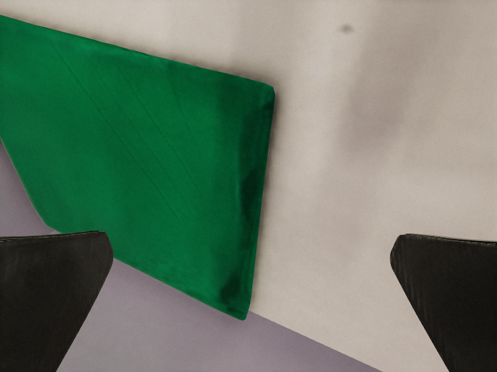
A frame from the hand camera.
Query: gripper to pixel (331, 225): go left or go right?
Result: right
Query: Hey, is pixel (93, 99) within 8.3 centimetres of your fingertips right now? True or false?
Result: False
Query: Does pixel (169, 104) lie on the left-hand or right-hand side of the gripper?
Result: left
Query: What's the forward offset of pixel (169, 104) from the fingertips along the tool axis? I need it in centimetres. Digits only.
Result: 8.4
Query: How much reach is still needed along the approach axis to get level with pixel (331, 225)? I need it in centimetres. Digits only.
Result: 5.5
